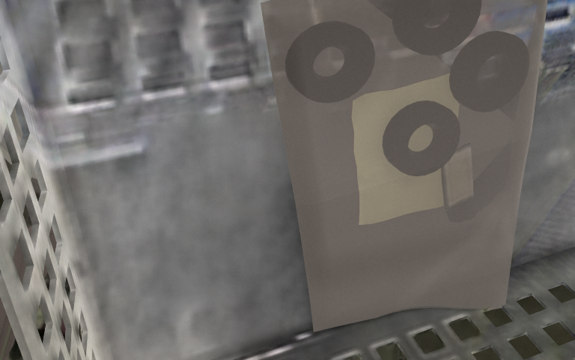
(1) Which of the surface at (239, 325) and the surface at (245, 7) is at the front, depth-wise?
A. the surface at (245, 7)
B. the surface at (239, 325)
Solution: A. the surface at (245, 7)
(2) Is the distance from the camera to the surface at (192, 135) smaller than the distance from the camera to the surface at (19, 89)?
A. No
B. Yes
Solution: A. No
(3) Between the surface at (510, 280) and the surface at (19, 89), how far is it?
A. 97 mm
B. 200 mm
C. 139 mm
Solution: B. 200 mm
